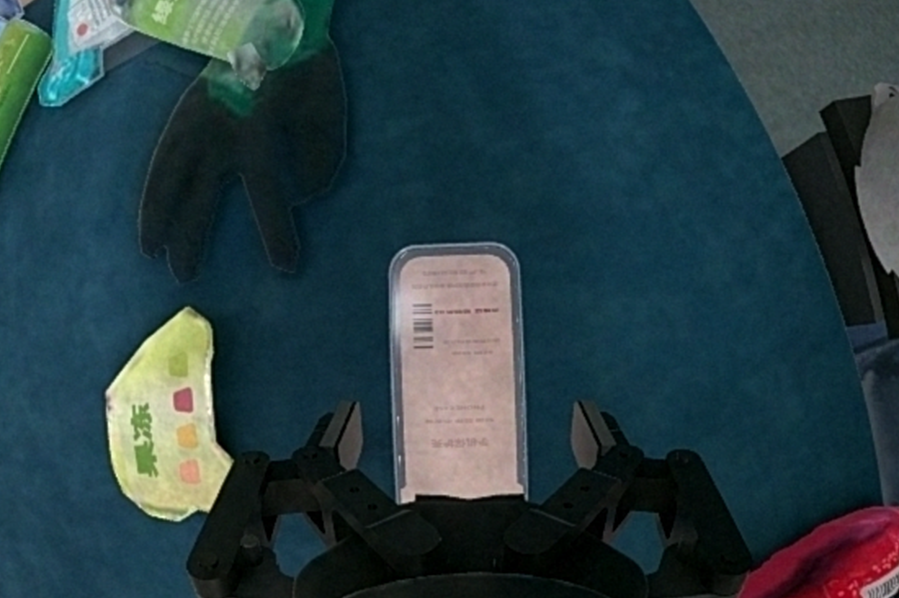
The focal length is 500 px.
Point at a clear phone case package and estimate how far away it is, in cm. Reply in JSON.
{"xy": [432, 394], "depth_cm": 24.6}
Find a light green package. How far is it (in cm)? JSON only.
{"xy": [162, 394], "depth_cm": 23.3}
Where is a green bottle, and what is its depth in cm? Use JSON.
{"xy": [236, 5], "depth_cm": 23.1}
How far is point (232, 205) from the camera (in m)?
0.280
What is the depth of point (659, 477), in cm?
13.6
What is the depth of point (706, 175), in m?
0.278
